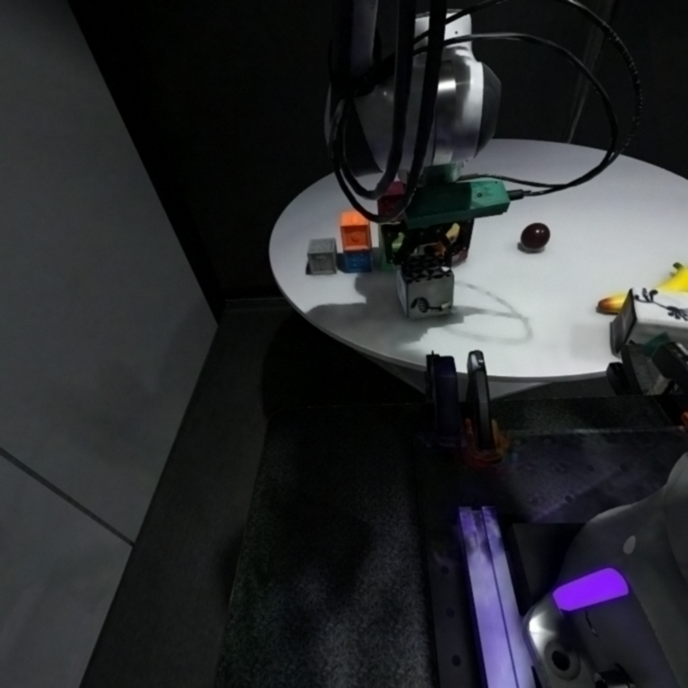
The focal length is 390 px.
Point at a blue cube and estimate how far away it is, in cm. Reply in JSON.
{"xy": [359, 264], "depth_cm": 79.9}
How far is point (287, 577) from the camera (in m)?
0.30
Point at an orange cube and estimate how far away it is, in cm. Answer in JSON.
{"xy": [357, 236], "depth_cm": 75.4}
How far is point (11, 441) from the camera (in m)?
0.82
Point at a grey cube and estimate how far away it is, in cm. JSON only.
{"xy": [318, 253], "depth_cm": 78.5}
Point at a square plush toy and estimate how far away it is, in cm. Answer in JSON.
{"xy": [433, 294], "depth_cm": 65.7}
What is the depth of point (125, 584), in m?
1.12
